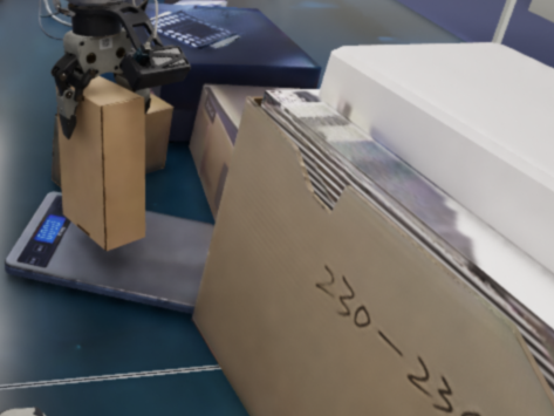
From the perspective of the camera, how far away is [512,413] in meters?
0.464

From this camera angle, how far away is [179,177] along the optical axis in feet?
3.617

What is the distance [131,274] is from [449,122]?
0.461 metres

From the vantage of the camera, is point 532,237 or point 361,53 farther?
point 361,53

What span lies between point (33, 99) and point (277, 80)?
469mm

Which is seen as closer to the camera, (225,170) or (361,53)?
(361,53)

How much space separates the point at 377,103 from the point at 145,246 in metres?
0.420

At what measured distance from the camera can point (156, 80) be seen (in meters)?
0.678

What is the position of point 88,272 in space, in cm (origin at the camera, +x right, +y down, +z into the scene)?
(-23.5, 8.0, 83.1)

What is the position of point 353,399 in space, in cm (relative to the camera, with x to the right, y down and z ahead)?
(5.8, 15.2, 58.6)

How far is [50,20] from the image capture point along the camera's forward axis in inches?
62.91

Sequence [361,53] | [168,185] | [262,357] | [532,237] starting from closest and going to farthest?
[532,237] < [361,53] < [262,357] < [168,185]

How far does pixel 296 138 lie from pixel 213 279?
8.63 inches

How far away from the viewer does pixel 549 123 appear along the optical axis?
0.572m

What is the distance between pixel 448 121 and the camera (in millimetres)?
549

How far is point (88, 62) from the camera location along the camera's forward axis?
719 millimetres

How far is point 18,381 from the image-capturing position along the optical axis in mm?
702
